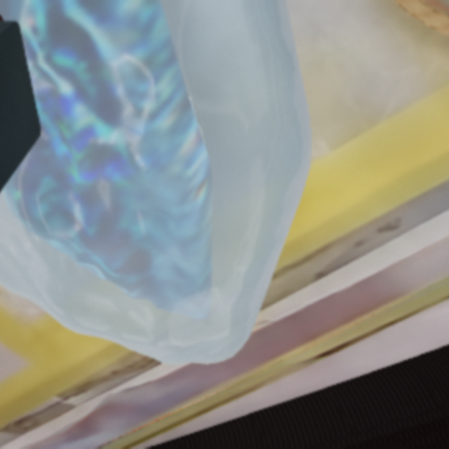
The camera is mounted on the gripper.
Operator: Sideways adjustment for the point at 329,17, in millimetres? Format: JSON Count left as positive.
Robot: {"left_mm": -20}
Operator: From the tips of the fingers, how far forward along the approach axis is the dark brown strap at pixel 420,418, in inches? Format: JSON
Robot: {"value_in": 4.1}
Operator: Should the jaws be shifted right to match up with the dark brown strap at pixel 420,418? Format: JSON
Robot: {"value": true}
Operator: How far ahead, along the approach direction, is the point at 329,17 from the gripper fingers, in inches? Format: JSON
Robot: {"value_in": 3.6}
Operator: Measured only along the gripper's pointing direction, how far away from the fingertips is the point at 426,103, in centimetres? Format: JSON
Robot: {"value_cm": 9.3}
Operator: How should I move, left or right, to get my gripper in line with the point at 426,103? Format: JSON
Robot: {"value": "right"}
